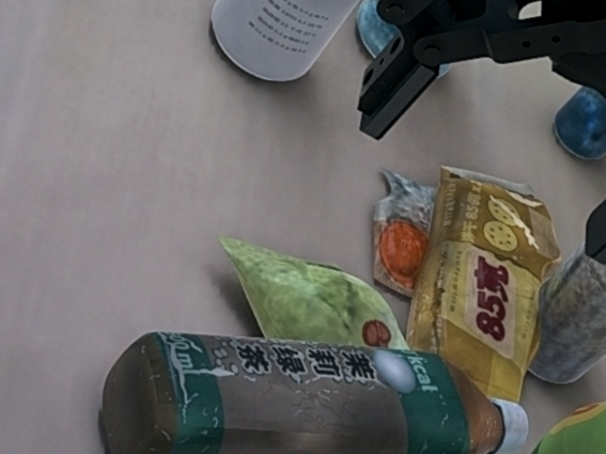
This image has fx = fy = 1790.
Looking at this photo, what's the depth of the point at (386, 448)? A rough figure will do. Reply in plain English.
Maybe 0.85 m.

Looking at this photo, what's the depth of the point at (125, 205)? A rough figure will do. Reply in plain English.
Maybe 0.93 m.

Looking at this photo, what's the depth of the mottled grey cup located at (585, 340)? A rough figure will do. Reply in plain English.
Maybe 0.98 m.

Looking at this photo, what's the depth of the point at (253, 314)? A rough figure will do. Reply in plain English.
Maybe 0.93 m.

